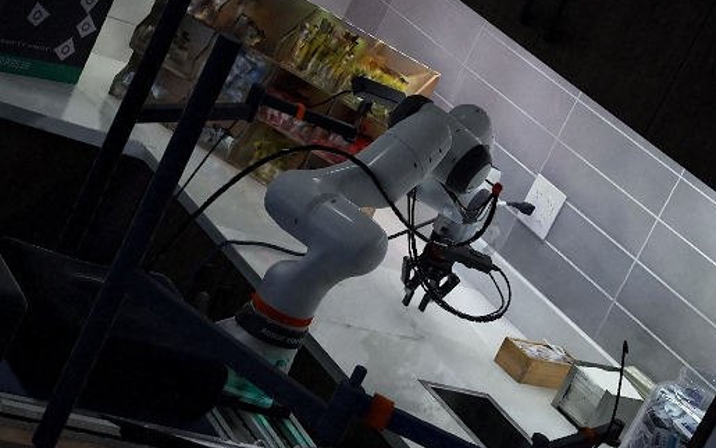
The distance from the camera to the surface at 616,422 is 2.99 metres.
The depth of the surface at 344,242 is 3.29 metres.
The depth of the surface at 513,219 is 4.45 metres.
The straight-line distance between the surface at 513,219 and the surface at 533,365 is 0.56 metres.
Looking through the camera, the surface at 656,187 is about 4.10 metres away.
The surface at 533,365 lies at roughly 3.99 metres from the camera.
